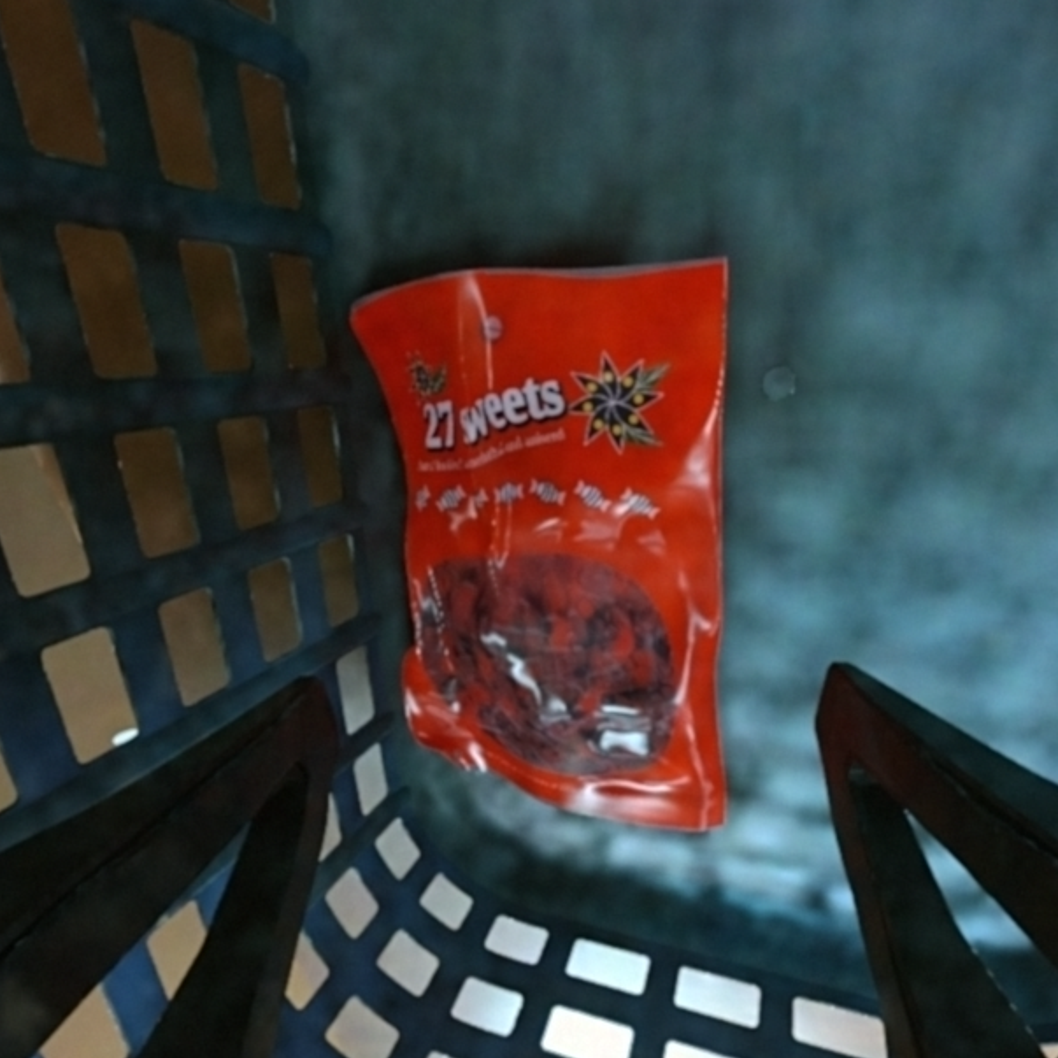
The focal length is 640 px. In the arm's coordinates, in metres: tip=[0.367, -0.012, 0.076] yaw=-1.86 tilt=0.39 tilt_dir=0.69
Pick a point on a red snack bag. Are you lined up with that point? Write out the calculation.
Red snack bag: at (585, 616)
Where the gripper would land: (666, 558)
Offset right in the image ≈ -0.021 m
Offset up in the image ≈ -0.018 m
Image right, in the arm's axes = (cos(yaw), sin(yaw)) = (cos(-1.86), sin(-1.86)) = (-0.285, -0.958)
Image up, in the arm's axes = (-sin(yaw), cos(yaw)) = (0.958, -0.285)
Move = offset right × image right + offset up × image up = -0.021 × (-0.285, -0.958) + (-0.018) × (0.958, -0.285) = (-0.011, 0.025) m
Target = tip + move = (0.367, -0.012) + (-0.011, 0.025) = (0.356, 0.013) m
Length of the move = √((-0.011)² + 0.025²) = 0.027 m
Lined up (within 0.02 m)? 0.027 ≥ 0.02, so no
